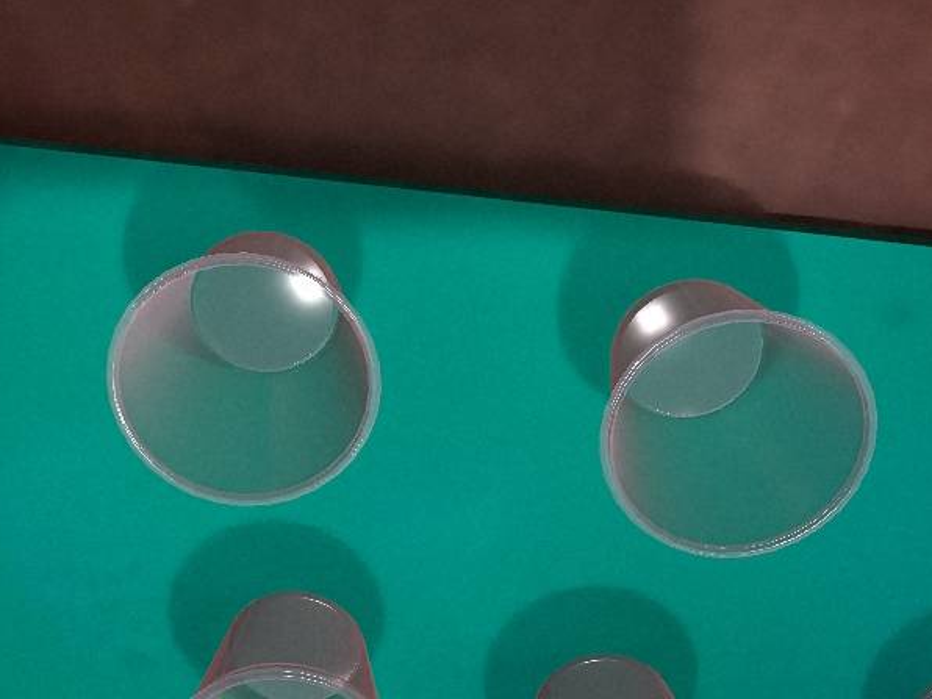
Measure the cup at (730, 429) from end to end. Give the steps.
Actual size ≈ 4.0 cm
Edges: (611, 378), (858, 485)
Apparent size = sqrt((858 - 611)^2 + (485 - 378)^2) = 269 px
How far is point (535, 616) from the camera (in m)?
0.250
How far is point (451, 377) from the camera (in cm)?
23.3
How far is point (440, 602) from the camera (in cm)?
24.9
